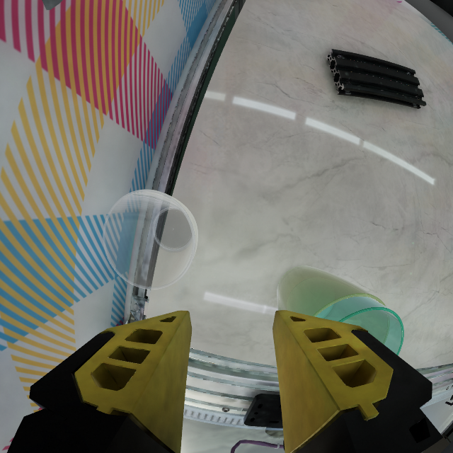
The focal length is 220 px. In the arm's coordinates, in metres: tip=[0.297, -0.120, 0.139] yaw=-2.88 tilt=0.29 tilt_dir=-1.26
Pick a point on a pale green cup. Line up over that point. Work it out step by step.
Pale green cup: at (321, 291)
Spot straight below the gripper: (232, 252)
Error right in the picture ≈ 0.061 m
Error up in the picture ≈ -0.008 m
Picture right, in the arm's axes = (cos(yaw), sin(yaw)) = (cos(-2.88), sin(-2.88)) = (-0.966, -0.259)
Picture up, in the arm's axes = (-sin(yaw), cos(yaw)) = (0.259, -0.966)
Move = error right × picture right + error up × picture up = 0.061 × (-0.966, -0.259) + (-0.008) × (0.259, -0.966) = (-0.061, -0.008) m
Target = tip + move = (0.297, -0.120) + (-0.061, -0.008) = (0.236, -0.128) m
Distance to move = √((-0.061)² + (-0.008)²) = 0.062 m
Lined up to begin with (within 0.02 m)? 0.062 ≥ 0.02, so no
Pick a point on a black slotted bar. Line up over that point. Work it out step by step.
Black slotted bar: at (391, 81)
Spot straight below the gripper: (232, 252)
Error right in the picture ≈ 0.209 m
Error up in the picture ≈ 0.217 m
Picture right, in the arm's axes = (cos(yaw), sin(yaw)) = (cos(-2.88), sin(-2.88)) = (-0.966, -0.259)
Picture up, in the arm's axes = (-sin(yaw), cos(yaw)) = (0.259, -0.966)
Move = error right × picture right + error up × picture up = 0.209 × (-0.966, -0.259) + 0.217 × (0.259, -0.966) = (-0.146, -0.264) m
Target = tip + move = (0.297, -0.120) + (-0.146, -0.264) = (0.151, -0.384) m
Distance to move = √((-0.146)² + (-0.264)²) = 0.302 m
Lined up to begin with (within 0.02 m)? 0.302 ≥ 0.02, so no
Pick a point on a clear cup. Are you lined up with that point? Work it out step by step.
Clear cup: at (166, 250)
Spot straight below the gripper: (232, 252)
Error right in the picture ≈ -0.070 m
Error up in the picture ≈ 0.003 m
Picture right, in the arm's axes = (cos(yaw), sin(yaw)) = (cos(-2.88), sin(-2.88)) = (-0.966, -0.259)
Picture up, in the arm's axes = (-sin(yaw), cos(yaw)) = (0.259, -0.966)
Move = error right × picture right + error up × picture up = -0.070 × (-0.966, -0.259) + 0.003 × (0.259, -0.966) = (0.068, 0.015) m
Target = tip + move = (0.297, -0.120) + (0.068, 0.015) = (0.365, -0.105) m
Distance to move = √(0.068² + 0.015²) = 0.070 m
Lined up (within 0.02 m)? 0.070 ≥ 0.02, so no
